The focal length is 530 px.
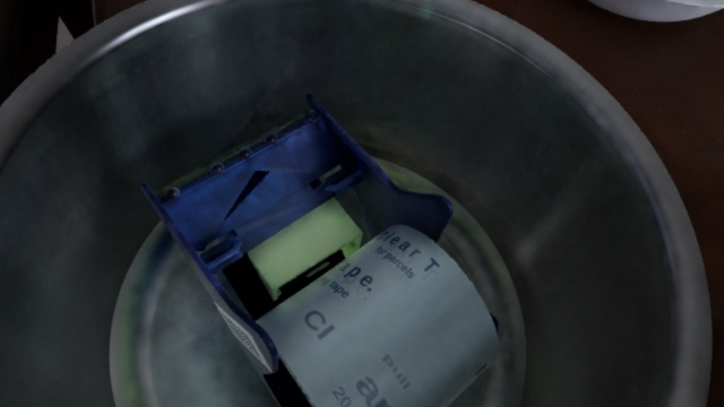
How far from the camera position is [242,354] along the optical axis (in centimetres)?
16.8

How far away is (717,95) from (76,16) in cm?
42.8

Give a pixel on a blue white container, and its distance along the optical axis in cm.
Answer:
(345, 367), 12.1 cm

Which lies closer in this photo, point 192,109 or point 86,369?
point 86,369

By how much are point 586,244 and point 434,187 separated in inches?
2.64

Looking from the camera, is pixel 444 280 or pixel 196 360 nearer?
pixel 444 280

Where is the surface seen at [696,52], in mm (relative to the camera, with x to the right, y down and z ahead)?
(170, -77, 272)

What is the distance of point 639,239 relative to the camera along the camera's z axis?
4.89 inches

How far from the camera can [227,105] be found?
170 millimetres

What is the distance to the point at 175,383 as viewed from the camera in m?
0.162

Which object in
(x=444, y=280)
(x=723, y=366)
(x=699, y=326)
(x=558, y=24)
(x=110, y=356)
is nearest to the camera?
(x=699, y=326)

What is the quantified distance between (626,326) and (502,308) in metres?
0.062

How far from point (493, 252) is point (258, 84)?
3.92 inches

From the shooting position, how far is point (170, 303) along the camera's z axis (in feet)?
0.571

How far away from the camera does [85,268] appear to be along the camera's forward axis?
0.145 m

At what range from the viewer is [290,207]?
0.508 ft

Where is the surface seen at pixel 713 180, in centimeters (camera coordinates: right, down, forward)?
(15.2, -1.0, 23.1)

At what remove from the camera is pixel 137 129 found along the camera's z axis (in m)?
0.150
